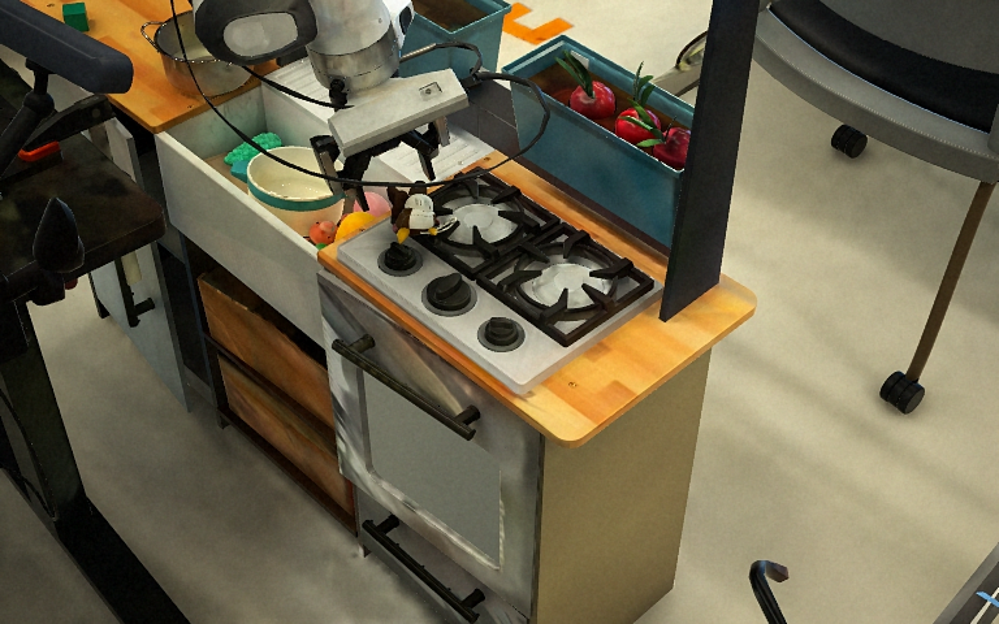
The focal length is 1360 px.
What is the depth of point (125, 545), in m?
1.88
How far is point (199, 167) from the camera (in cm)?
165.0
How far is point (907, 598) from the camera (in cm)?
187.5
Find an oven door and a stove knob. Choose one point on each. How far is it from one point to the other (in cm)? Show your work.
Oven door: pixel (386, 434), depth ≈ 162.5 cm
Stove knob: pixel (449, 298), depth ≈ 142.7 cm
Gap across the image ≈ 18.1 cm
Depth gap = 162.5 − 142.7 = 19.8 cm
Total distance = √(gap across the image² + depth gap²) = √(18.1² + 19.8²) = 26.8 cm
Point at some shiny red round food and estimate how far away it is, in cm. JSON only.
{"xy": [601, 105], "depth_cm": 145.7}
